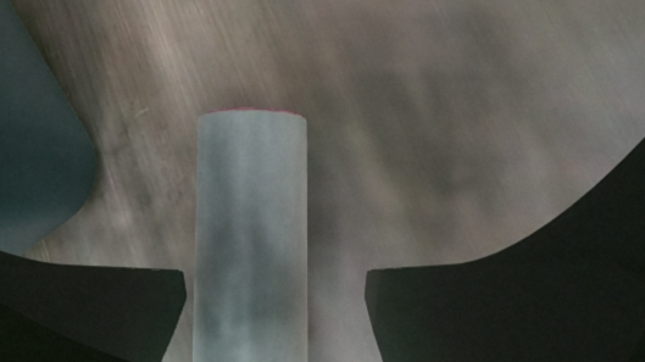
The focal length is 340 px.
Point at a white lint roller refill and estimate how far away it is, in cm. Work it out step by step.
Position in the image: (270, 291)
Endpoints: (195, 255), (307, 255)
Span in the image = 307 - 195 = 112 px
Real span ≈ 4.0 cm
Depth = focal length * real span / span in the image = 340 * 4.0 / 112 = 12.1 cm
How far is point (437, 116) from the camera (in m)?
0.148
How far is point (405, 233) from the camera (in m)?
0.146
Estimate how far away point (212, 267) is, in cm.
11.5
